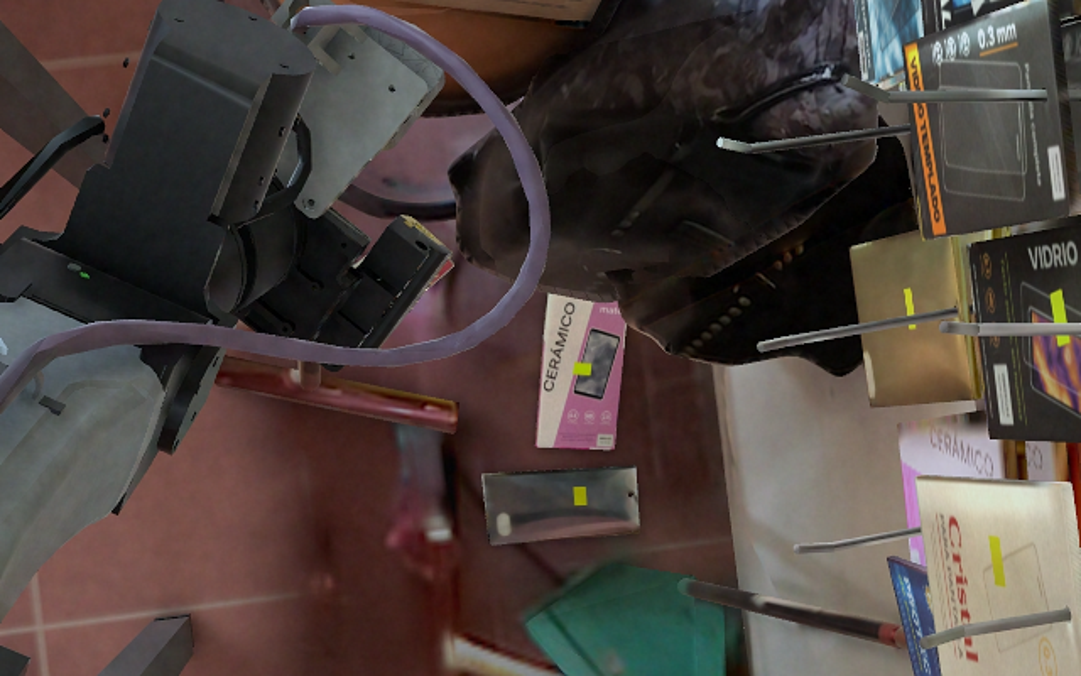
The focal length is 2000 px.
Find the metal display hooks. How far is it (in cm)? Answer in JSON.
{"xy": [1027, 95], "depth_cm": 71.9}
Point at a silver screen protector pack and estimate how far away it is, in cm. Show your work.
Pixel: (536, 517)
Endpoints: (485, 509), (638, 499)
Apparent span = √((638 − 485)² + (509 − 499)²) = 153 px
Real span ≈ 17.5 cm
Distance = focal length × real span ÷ apparent span = 2000 × 17.5 ÷ 153 = 228.8 cm
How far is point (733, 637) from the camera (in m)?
2.285
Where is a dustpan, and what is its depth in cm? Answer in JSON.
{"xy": [593, 621], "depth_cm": 223.0}
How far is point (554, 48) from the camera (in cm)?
147.2
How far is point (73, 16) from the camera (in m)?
2.243
